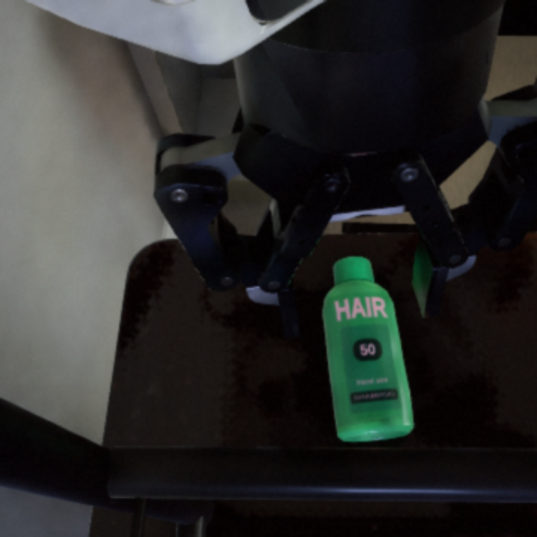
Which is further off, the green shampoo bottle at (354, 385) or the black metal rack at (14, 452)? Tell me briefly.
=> The green shampoo bottle, by depth.
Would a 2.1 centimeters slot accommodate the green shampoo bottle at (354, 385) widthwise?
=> No
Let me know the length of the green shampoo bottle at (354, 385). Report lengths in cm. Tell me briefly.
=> That's around 8.4 centimeters.
